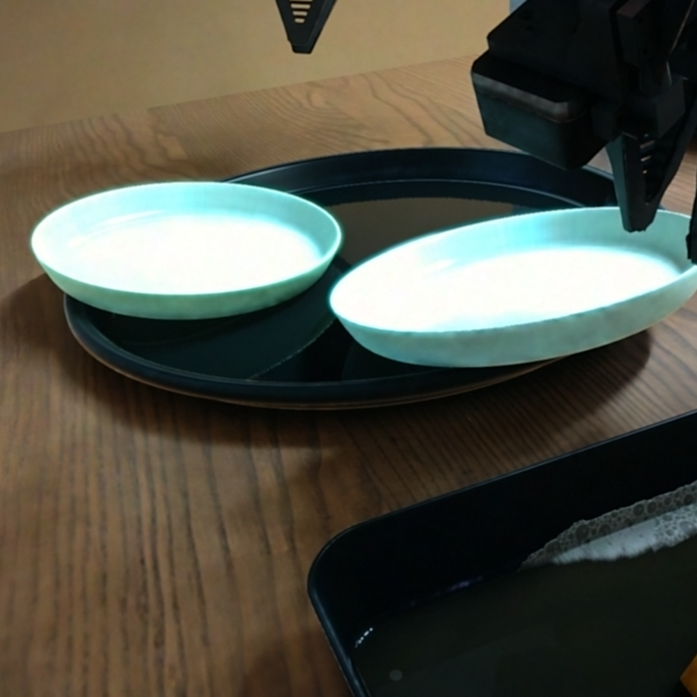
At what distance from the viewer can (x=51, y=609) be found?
0.287 m

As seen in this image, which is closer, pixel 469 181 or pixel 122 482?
pixel 122 482

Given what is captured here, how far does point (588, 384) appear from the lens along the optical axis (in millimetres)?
374

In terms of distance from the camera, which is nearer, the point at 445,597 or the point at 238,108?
the point at 445,597

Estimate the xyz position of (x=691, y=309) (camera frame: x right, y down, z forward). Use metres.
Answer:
(0.177, -0.020, 0.424)

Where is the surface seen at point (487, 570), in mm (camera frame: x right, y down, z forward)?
(44, 71, 263)

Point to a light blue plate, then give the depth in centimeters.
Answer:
(423,311), 42.6 centimeters

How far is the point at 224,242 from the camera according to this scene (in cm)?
54.1

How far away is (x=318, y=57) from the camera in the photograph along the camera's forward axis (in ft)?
3.421

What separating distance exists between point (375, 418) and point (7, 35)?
31.59 inches

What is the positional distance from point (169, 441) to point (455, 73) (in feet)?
2.506

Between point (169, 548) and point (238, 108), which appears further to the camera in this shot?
point (238, 108)

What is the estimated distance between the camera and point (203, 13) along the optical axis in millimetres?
984

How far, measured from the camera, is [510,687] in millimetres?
230

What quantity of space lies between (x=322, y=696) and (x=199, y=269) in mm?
311

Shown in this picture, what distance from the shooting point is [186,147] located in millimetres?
827

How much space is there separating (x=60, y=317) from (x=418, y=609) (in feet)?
1.080

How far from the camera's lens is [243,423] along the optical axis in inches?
14.82
